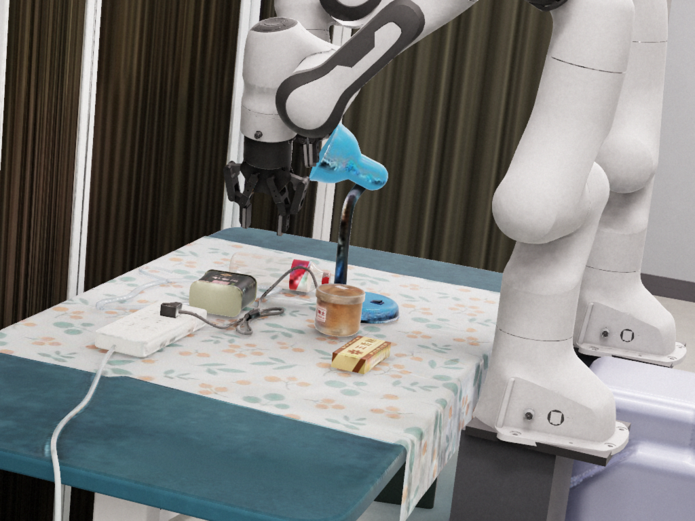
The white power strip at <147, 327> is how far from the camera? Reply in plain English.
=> Close to 2.39 m.
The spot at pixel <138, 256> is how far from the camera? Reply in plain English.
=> Close to 3.11 m.
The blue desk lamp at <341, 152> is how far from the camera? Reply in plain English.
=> Close to 2.62 m.
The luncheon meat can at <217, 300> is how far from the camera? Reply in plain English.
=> Close to 2.58 m.
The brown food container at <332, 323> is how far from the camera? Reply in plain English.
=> Close to 2.52 m.
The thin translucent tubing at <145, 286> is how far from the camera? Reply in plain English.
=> Close to 2.69 m.
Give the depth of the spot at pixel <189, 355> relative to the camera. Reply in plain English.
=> The depth is 2.36 m.
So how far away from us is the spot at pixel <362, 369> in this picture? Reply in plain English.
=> Maybe 2.35 m.
